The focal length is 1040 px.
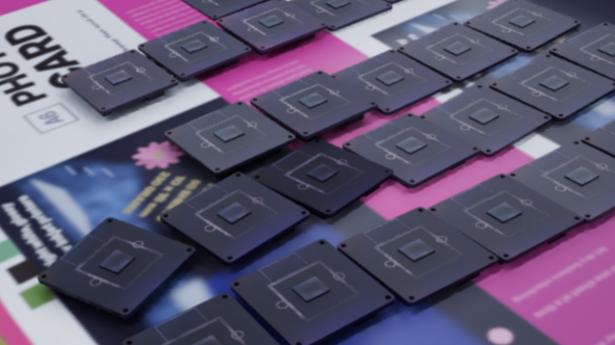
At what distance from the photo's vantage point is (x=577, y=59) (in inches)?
17.46

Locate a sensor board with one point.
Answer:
[218,142]

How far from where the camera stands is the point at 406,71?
44.1 centimetres

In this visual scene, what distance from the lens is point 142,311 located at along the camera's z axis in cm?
32.6

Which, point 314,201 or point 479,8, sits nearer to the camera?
point 314,201

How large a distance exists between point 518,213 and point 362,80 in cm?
10.9

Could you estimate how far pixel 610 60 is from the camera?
1.447 ft

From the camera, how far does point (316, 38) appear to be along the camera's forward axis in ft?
1.552

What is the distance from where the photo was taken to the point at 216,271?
34.0cm

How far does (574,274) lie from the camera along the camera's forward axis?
1.096ft

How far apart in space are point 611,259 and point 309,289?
100 millimetres

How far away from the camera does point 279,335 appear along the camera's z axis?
30.6 centimetres

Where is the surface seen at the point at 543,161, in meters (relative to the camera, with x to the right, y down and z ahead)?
(0.086, -0.004, 0.382)

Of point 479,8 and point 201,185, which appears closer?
point 201,185

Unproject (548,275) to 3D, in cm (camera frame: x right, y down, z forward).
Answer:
(7.7, 3.3, 33.4)

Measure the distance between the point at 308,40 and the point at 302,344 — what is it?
201 millimetres

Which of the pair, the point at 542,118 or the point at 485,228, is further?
the point at 542,118

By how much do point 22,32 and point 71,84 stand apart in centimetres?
7.0
